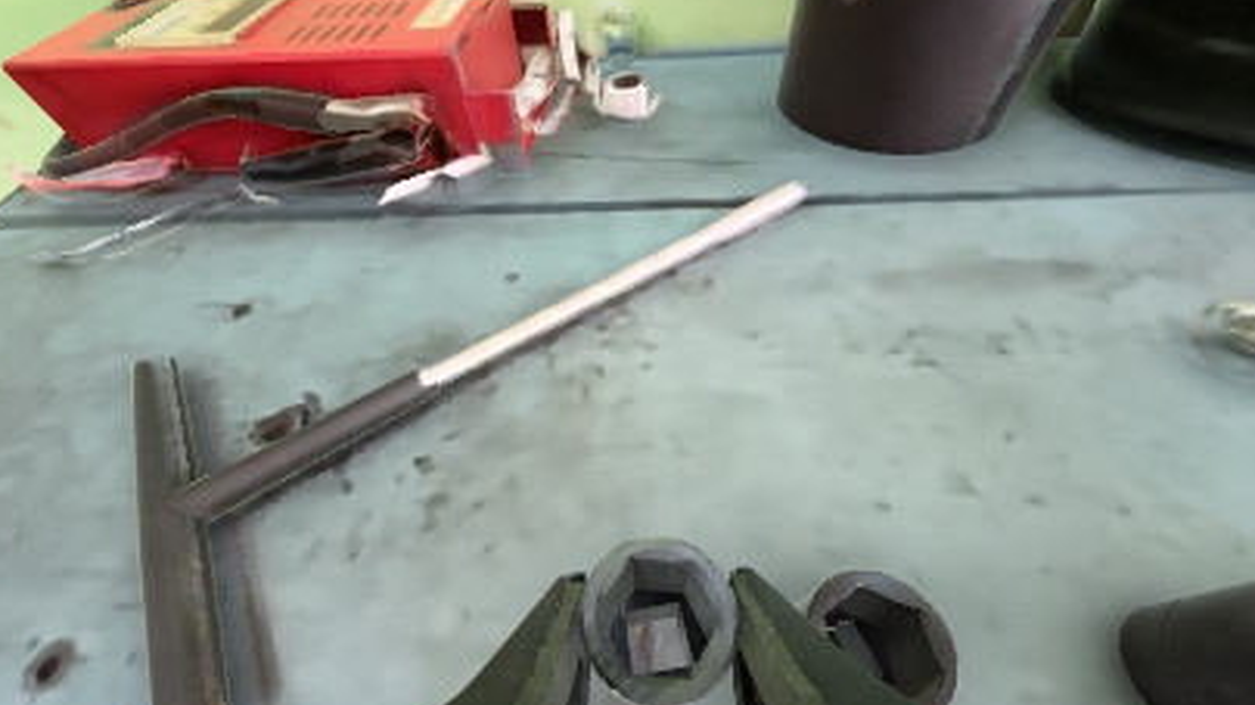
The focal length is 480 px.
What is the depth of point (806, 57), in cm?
24.8
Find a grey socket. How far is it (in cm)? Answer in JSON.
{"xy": [660, 594], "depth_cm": 9.8}
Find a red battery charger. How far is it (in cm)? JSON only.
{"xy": [455, 57], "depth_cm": 22.4}
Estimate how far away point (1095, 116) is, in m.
0.248
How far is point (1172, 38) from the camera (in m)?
0.207
